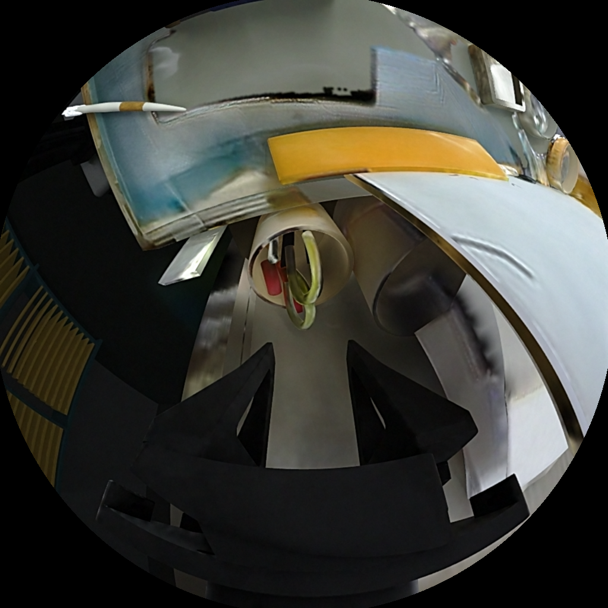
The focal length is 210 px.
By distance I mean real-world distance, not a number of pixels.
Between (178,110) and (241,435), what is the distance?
20.6cm

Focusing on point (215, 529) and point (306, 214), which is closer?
point (215, 529)

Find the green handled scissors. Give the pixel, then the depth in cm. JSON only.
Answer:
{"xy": [300, 287], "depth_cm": 15.4}

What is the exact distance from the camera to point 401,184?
0.267 ft

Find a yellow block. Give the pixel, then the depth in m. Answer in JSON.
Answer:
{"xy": [302, 148], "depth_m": 0.110}

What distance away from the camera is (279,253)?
0.25 metres

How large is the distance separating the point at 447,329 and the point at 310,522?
0.434ft

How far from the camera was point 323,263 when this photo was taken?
22.3 cm

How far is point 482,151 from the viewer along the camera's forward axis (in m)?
0.10

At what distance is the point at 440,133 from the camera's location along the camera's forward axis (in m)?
0.11

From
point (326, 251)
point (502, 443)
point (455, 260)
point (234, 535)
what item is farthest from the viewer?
point (326, 251)

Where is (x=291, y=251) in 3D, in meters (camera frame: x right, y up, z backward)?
(-0.009, 0.039, -0.154)

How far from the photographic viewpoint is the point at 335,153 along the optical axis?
0.353 feet

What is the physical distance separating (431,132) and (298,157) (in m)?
0.11

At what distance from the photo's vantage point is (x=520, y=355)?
0.211 ft

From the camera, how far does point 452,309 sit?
0.12 meters

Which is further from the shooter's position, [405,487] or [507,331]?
[507,331]

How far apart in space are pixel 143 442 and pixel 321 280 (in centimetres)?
12.2

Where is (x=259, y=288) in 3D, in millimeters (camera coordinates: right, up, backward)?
(-38, 13, -180)
